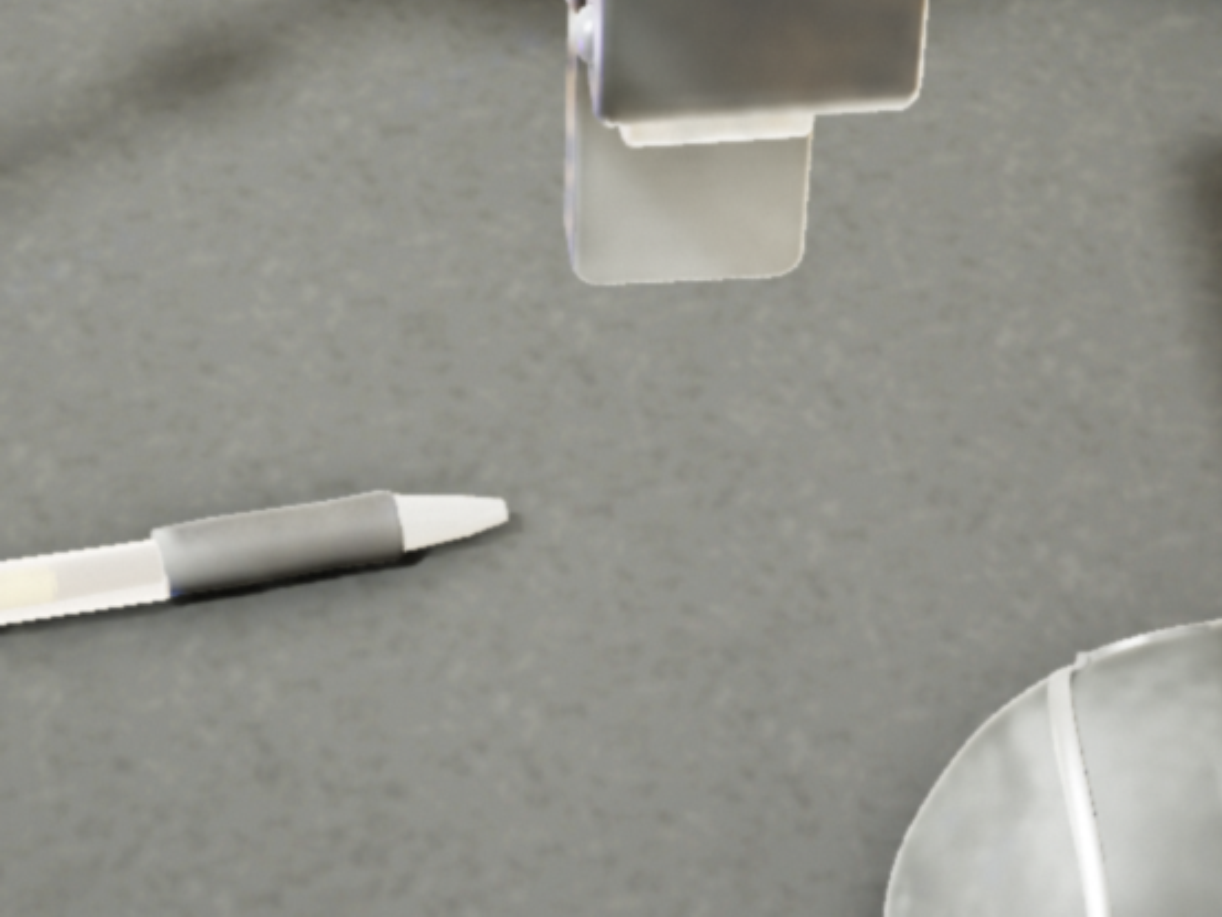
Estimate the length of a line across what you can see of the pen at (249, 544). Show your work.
Real span: about 1.1 cm
Edges: (244, 513), (256, 583)
Apparent span = sqrt((256 - 244)^2 + (583 - 513)^2) = 71 px
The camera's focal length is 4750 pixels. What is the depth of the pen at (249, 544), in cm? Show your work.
Distance = focal length * real span / apparent span = 4750 * 1.1 / 71 = 73.6 cm
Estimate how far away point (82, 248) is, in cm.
80.8
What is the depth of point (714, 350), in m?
0.798
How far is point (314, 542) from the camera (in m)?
0.751
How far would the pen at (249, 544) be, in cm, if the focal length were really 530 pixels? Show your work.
Distance = focal length * real span / apparent span = 530 * 1.1 / 71 = 8.2 cm
